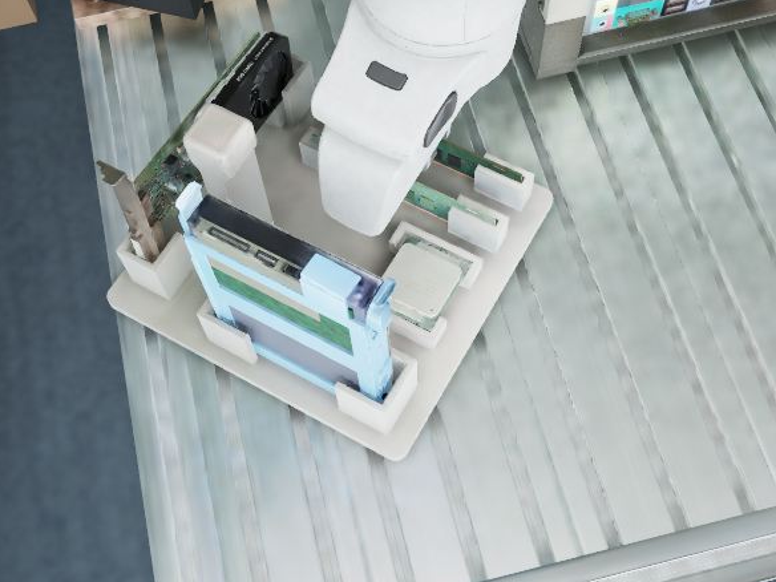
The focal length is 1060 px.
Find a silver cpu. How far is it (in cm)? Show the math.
Location: (440, 270)
Edge pixels: (390, 264), (450, 300)
Span in the image = sqrt((450 - 390)^2 + (300 - 264)^2) = 70 px
Real span: about 4.3 cm
Depth = focal length * real span / span in the image = 1060 * 4.3 / 70 = 65.1 cm
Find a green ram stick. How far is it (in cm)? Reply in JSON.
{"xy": [417, 190], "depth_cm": 67.5}
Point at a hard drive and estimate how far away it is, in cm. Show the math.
Location: (249, 290)
Edge pixels: (188, 250), (390, 349)
Span in the image = sqrt((390 - 188)^2 + (349 - 250)^2) = 225 px
Real span: about 11.8 cm
Depth = focal length * real span / span in the image = 1060 * 11.8 / 225 = 55.6 cm
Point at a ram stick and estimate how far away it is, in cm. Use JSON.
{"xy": [456, 160], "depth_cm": 69.1}
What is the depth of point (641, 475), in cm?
61.8
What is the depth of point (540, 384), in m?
0.645
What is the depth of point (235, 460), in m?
0.646
